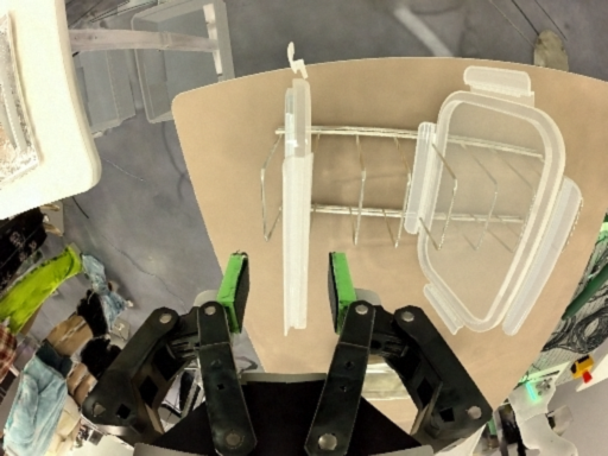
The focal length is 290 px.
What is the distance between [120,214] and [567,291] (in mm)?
1957

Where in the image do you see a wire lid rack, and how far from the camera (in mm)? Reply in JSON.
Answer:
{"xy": [394, 133], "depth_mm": 257}

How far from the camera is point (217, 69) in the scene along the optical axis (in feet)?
3.315

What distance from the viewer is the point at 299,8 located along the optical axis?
890 millimetres

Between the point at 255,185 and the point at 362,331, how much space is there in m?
0.247

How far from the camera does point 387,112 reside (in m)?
0.261

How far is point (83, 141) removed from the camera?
321mm

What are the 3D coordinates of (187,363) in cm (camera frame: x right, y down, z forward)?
(-5.3, 6.1, 11.2)

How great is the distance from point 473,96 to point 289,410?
0.237m

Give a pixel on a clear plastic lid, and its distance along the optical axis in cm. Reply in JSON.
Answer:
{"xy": [293, 222], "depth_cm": 15.3}

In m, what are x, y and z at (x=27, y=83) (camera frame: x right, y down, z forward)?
(-0.455, -0.238, 0.272)

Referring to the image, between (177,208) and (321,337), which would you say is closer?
(321,337)

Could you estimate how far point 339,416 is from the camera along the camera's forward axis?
0.069m

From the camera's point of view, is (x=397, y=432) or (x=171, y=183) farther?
(x=171, y=183)

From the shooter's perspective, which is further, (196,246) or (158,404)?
(196,246)

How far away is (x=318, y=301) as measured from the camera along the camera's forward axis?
0.401m

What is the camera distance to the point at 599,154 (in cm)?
22.9

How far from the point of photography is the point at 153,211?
1.456 m

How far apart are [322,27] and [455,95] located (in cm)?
98.0
